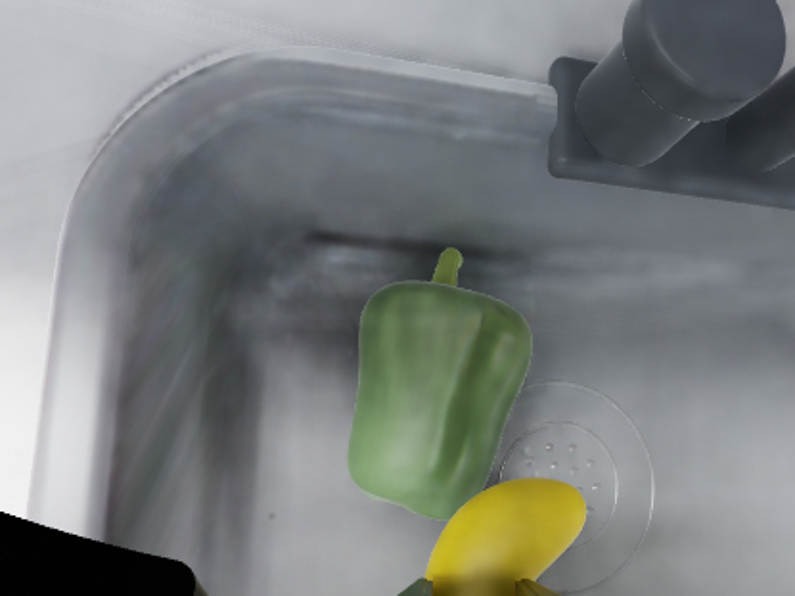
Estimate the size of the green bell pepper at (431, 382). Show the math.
True size ≈ 5.3 cm
Edge pixels: (391, 503), (463, 287)
Size in pixels = sqrt((463 - 391)^2 + (503 - 287)^2) = 228 px
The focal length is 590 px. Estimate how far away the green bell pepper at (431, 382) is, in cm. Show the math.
Depth = focal length * true size / size in pixels = 590 * 5.3 / 228 = 13.7 cm
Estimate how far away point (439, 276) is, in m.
0.158
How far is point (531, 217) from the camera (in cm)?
16.5
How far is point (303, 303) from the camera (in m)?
0.173
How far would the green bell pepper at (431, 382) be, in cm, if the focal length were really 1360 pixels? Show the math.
Depth = focal length * true size / size in pixels = 1360 * 5.3 / 228 = 31.6 cm
